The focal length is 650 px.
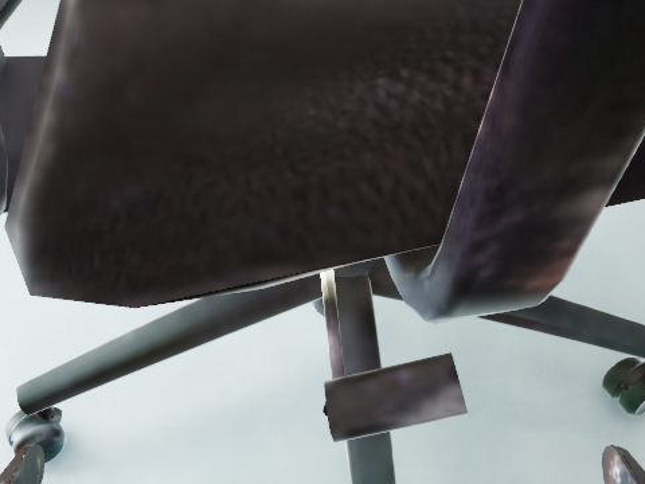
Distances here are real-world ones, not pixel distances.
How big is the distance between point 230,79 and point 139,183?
0.07 m

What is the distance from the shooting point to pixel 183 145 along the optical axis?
30.1cm

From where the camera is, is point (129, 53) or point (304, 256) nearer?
point (304, 256)

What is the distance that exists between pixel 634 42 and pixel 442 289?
0.13 m

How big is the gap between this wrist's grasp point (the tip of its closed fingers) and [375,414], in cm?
27.9

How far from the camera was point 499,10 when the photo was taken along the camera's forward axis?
346 millimetres

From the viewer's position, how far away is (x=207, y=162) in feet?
0.98

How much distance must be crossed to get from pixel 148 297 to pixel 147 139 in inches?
2.91

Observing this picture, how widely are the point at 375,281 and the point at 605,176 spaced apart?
0.43m

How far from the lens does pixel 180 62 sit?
0.33m

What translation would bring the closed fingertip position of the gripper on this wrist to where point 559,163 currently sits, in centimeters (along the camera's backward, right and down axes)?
(-10.3, 8.3, -5.8)

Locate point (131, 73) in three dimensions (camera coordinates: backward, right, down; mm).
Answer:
(-333, -98, -86)

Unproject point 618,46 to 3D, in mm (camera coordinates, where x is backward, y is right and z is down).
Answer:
(-199, 89, -59)

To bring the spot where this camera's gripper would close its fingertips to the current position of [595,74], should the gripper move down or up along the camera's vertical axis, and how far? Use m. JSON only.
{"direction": "up", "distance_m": 0.082}

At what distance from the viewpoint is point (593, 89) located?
0.687 feet

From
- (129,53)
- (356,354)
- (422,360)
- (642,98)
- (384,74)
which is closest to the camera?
(642,98)

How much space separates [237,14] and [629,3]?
21.8cm

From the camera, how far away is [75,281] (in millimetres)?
296

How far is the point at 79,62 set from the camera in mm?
358

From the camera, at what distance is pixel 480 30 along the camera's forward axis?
1.103 feet

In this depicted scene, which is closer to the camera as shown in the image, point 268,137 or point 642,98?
point 642,98

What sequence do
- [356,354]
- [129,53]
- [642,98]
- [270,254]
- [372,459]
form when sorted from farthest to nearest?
[356,354]
[372,459]
[129,53]
[270,254]
[642,98]

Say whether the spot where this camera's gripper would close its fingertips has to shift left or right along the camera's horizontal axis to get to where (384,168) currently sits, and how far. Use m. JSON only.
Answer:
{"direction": "right", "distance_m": 0.028}

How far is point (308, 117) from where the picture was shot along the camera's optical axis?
0.31 meters

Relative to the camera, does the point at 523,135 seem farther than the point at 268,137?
No

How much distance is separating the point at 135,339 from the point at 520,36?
0.52m

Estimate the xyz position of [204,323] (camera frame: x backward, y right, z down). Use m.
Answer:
(-0.643, -0.116, 0.080)
